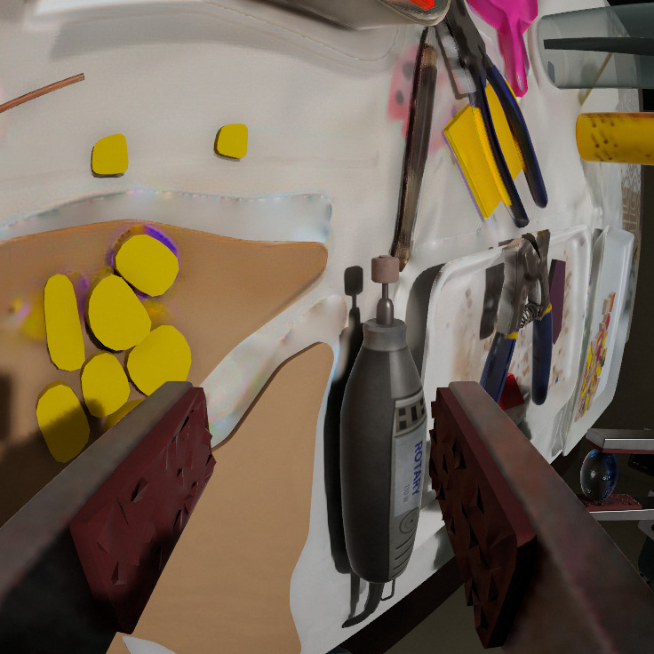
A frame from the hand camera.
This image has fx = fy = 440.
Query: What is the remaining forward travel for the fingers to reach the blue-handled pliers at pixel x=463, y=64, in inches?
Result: About 8 inches, forward only.
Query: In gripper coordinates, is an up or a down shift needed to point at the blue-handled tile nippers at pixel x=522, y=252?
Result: It's up in the gripper's frame.
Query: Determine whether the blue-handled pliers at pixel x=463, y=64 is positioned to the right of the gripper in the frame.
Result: Yes.
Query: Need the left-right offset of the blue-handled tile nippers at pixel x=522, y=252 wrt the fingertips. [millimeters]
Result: Close to 123 millimeters right.
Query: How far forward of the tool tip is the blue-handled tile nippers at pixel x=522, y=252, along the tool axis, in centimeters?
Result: Approximately 21 centimeters.
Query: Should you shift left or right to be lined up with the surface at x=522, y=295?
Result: From what I can see, right.
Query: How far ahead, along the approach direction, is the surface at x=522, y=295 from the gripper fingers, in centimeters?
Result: 22 centimeters forward.
